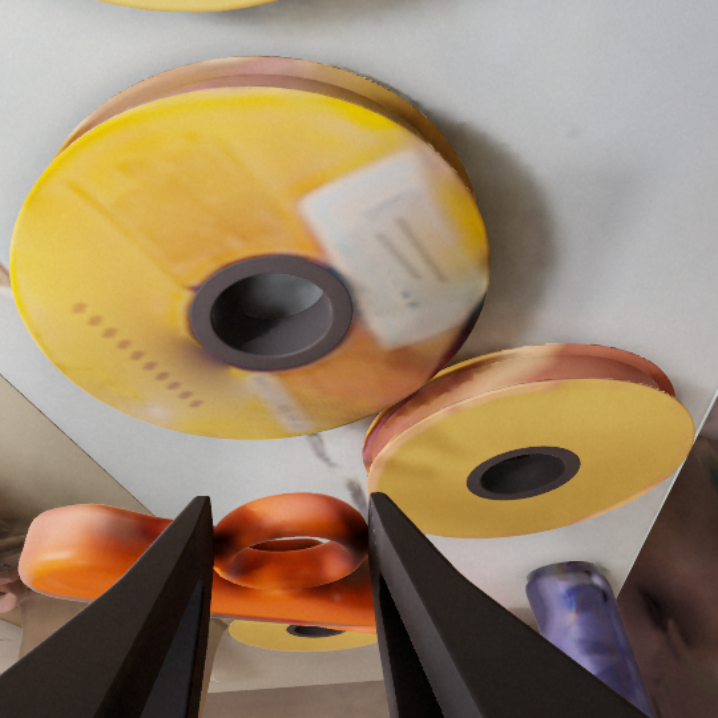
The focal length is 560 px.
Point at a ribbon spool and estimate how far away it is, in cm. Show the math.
Location: (583, 418)
Edges: (367, 472), (686, 408)
Size in pixels = sqrt((686 - 367)^2 + (472 - 408)^2) = 325 px
Physical size: about 11.0 cm
Depth = focal length * physical size / size in pixels = 560 * 11.0 / 325 = 19.0 cm
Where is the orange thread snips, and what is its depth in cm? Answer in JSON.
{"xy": [290, 568], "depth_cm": 12.6}
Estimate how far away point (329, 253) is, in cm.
13.3
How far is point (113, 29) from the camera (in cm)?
11.2
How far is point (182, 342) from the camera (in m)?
0.153
